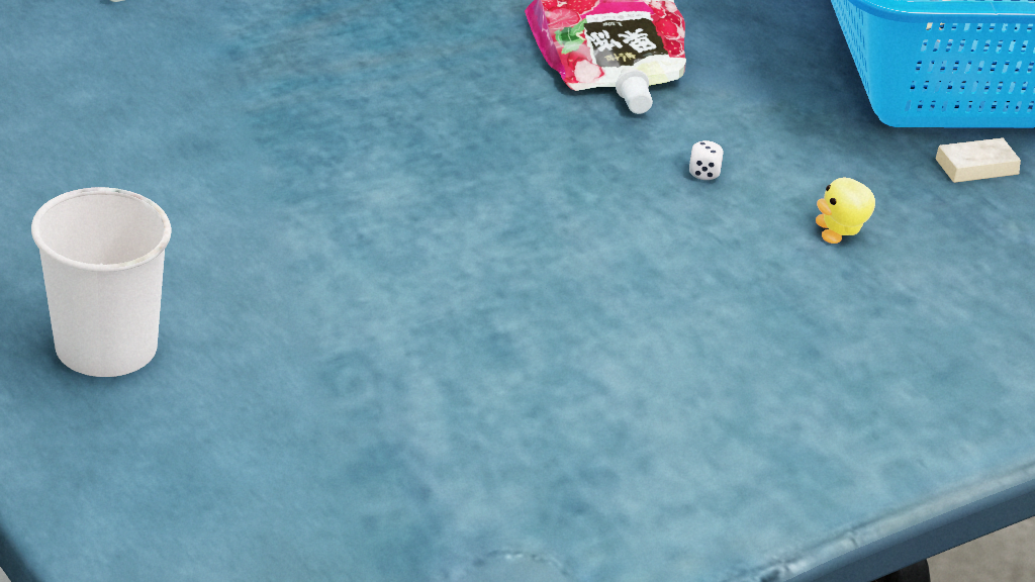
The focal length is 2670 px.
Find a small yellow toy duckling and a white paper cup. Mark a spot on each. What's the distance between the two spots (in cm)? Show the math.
Small yellow toy duckling: pixel (841, 195), depth ≈ 150.5 cm
White paper cup: pixel (118, 234), depth ≈ 138.9 cm
Gap in the image plane ≈ 39.0 cm
Depth gap = 150.5 - 138.9 = 11.6 cm
Distance = √(gap in the image plane² + depth gap²) = √(39.0² + 11.6²) = 40.7 cm
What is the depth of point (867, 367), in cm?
142.5
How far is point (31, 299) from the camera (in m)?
1.421
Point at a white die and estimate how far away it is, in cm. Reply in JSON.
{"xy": [709, 162], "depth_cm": 155.1}
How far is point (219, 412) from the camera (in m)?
1.355
